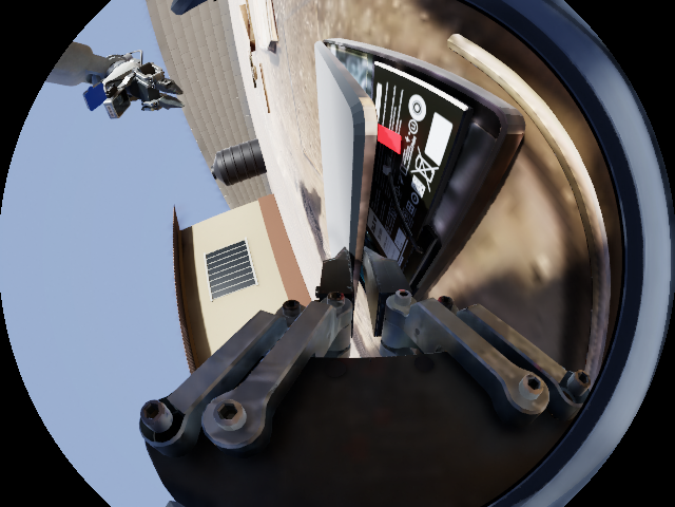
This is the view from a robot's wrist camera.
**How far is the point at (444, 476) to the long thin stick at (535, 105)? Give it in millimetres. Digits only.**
104

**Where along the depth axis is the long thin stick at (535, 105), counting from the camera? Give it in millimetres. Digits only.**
48

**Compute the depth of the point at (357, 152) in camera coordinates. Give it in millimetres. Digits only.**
68

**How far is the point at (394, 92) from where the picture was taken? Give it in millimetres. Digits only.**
121

